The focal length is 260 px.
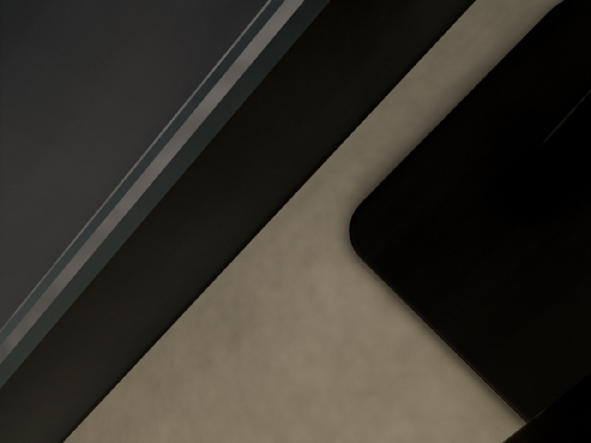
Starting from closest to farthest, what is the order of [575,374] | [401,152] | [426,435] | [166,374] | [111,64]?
[111,64]
[575,374]
[426,435]
[401,152]
[166,374]

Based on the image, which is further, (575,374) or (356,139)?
(356,139)

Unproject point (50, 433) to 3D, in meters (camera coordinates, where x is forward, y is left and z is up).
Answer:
(0.266, 0.255, -0.220)

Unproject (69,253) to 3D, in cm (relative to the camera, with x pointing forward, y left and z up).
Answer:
(15.2, 13.4, -1.9)

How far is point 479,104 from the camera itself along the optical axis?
177 millimetres

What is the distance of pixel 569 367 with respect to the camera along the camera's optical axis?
13.1cm

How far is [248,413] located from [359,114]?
268 millimetres

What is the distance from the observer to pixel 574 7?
16.8cm

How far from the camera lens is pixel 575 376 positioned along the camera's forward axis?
13.0 centimetres

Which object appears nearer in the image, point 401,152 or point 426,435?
point 426,435

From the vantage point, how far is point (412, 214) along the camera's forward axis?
0.178 metres

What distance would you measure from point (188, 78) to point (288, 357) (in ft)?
0.662

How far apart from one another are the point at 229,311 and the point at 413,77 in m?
0.260

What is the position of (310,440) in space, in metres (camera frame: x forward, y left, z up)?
(0.183, -0.011, -0.157)

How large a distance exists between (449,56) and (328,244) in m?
0.181

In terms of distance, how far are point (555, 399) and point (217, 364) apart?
0.742 feet

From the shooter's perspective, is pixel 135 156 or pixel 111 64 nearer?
pixel 111 64

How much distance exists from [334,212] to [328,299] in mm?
71

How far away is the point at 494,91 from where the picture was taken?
0.175m

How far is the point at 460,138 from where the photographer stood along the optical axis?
177 mm

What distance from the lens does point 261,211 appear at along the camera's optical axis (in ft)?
0.769

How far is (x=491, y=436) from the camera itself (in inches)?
5.76

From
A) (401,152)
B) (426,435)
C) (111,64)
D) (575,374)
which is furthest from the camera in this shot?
(401,152)
